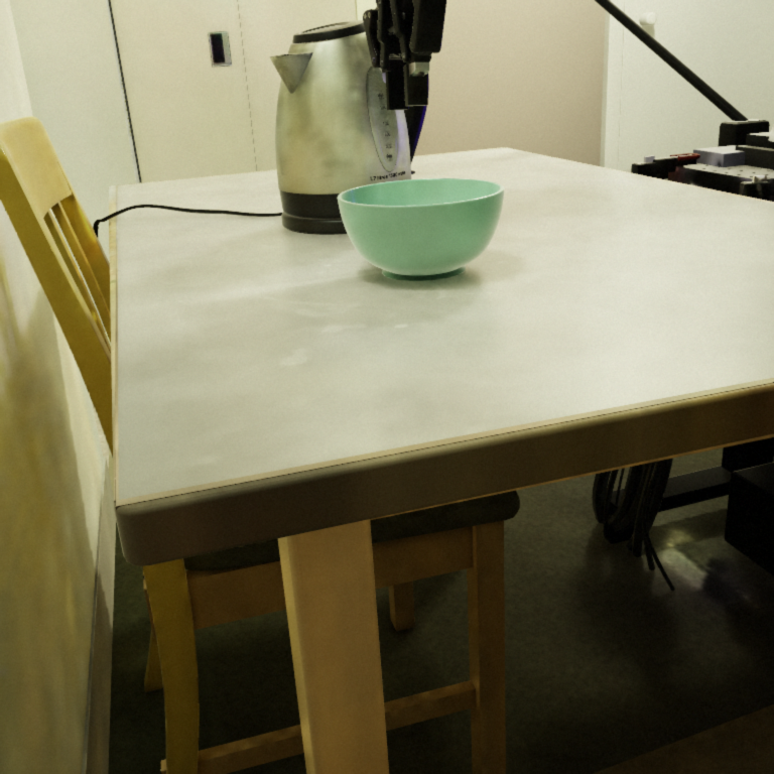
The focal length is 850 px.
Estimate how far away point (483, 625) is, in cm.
102.1
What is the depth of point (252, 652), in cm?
145.1
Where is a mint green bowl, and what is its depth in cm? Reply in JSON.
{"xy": [429, 221], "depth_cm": 69.5}
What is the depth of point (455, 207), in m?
0.69
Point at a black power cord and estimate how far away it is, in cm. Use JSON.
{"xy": [243, 214], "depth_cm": 109.8}
